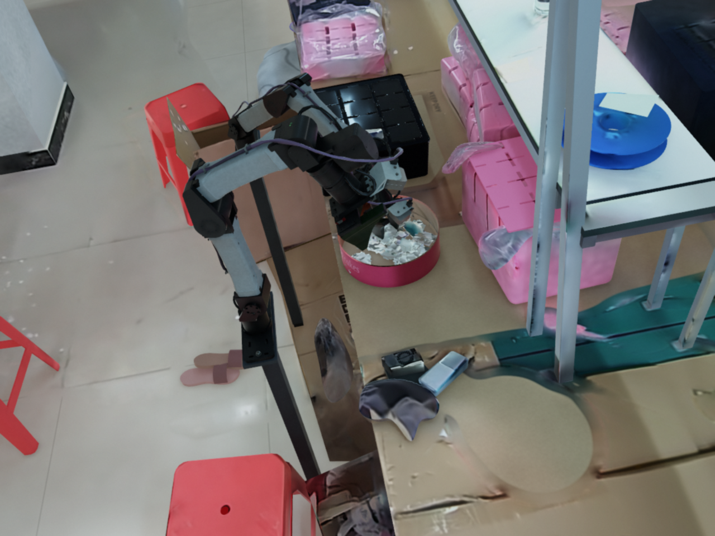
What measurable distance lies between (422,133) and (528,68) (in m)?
0.490

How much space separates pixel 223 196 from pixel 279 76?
7.819ft

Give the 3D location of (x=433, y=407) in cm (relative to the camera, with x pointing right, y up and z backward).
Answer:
(16.8, -30.8, -146.4)

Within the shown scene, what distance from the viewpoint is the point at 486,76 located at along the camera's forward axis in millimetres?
1920

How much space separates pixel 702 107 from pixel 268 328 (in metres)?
1.155

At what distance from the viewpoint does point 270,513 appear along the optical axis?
162.5 centimetres

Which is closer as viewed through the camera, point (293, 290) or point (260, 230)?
point (293, 290)

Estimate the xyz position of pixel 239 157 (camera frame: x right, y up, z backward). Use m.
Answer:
(-0.211, 0.198, -1.187)

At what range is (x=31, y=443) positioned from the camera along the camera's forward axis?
2.403 meters

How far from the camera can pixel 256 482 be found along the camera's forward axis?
1.684 metres

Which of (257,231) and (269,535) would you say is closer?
(269,535)

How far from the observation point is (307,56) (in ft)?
8.068

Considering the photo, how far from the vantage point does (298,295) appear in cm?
278.7

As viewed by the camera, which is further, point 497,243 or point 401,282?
point 401,282

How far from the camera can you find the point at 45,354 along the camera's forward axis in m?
2.603

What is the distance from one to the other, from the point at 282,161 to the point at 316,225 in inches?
70.25

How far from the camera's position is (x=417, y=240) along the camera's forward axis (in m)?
1.816

